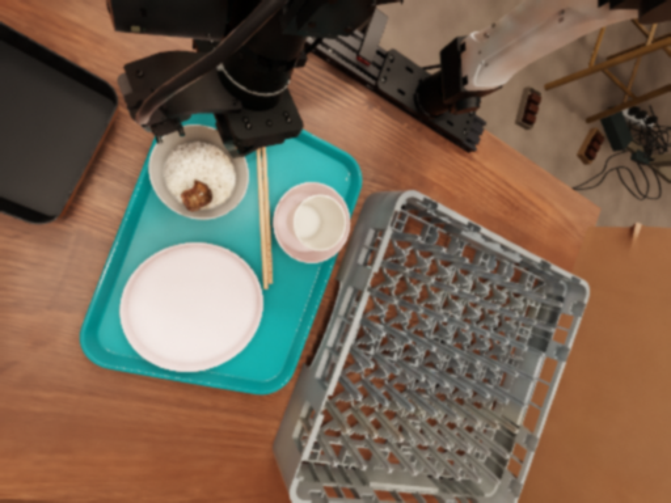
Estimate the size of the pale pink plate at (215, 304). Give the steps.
True size ~ 18.6 cm
Edges: (191, 242), (191, 371)
Size in pixels = 371 - 242 = 129 px
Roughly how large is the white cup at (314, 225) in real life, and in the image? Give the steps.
True size ~ 7.8 cm
Edges: (298, 241), (338, 202)
Size in pixels = sqrt((338 - 298)**2 + (241 - 202)**2) = 56 px
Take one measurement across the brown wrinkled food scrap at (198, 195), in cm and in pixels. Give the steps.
True size ~ 4.3 cm
Edges: (186, 208), (208, 186)
Size in pixels = sqrt((208 - 186)**2 + (208 - 186)**2) = 31 px
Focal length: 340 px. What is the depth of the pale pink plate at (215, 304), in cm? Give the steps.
Depth = focal length * true size / size in pixels = 340 * 18.6 / 129 = 49.0 cm
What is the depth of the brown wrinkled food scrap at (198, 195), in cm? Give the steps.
Depth = focal length * true size / size in pixels = 340 * 4.3 / 31 = 47.2 cm
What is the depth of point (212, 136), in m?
0.449
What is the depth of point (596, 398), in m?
0.673
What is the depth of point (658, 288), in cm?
65.2
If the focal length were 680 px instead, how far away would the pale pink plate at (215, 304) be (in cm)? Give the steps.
Depth = focal length * true size / size in pixels = 680 * 18.6 / 129 = 98.0 cm
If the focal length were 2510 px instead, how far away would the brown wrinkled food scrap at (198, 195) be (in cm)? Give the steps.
Depth = focal length * true size / size in pixels = 2510 * 4.3 / 31 = 348.2 cm
